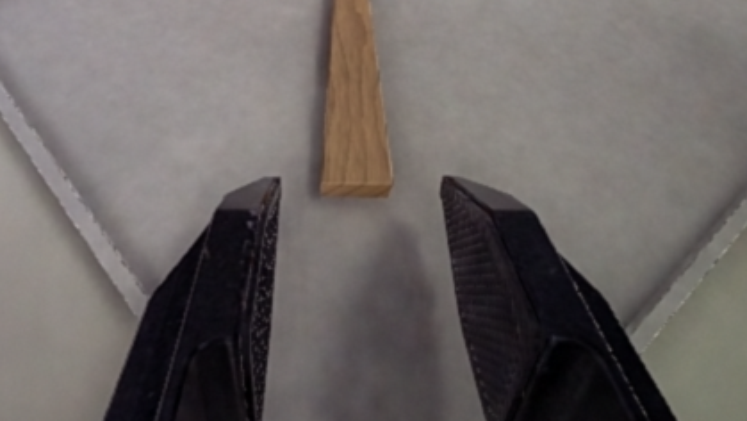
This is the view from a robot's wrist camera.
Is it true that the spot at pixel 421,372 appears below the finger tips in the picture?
yes

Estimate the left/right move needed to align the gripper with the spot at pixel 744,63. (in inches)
4.9 right

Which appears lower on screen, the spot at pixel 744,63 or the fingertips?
the fingertips

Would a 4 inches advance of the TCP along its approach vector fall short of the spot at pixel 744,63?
no

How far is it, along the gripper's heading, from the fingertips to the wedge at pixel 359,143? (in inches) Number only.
0.7

